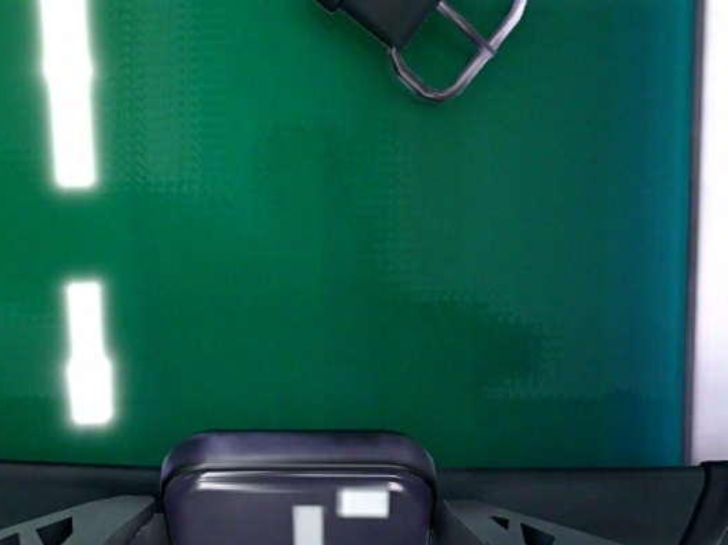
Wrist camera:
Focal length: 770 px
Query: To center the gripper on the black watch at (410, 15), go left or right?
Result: right
